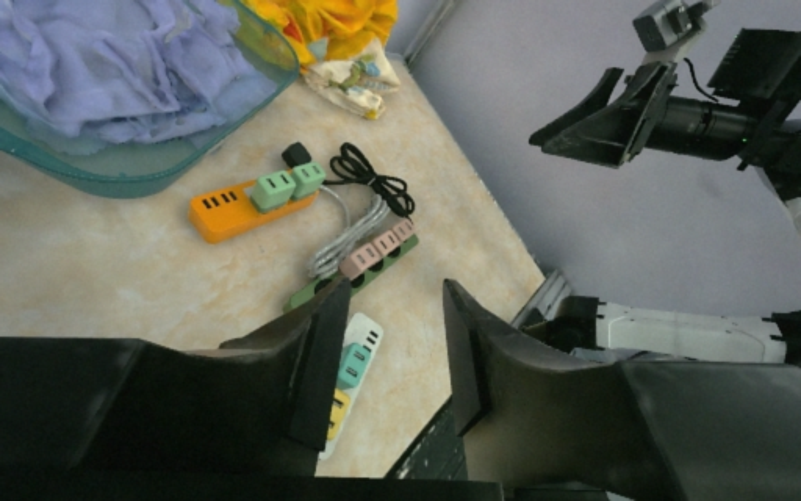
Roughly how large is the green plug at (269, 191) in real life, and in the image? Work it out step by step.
Real size ≈ 6.0 cm
Edges: (249, 199), (295, 182)
Size in the image = √((295 - 249)² + (199 - 182)²) = 49 px
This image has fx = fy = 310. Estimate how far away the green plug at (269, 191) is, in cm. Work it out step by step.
Depth = focal length · real size / size in the image = 310 · 6.0 / 49 = 38.0 cm
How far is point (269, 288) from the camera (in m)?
0.385
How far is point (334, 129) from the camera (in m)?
0.581
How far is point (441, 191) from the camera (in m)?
0.694
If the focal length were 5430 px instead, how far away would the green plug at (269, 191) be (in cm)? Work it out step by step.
Depth = focal length · real size / size in the image = 5430 · 6.0 / 49 = 664.9 cm
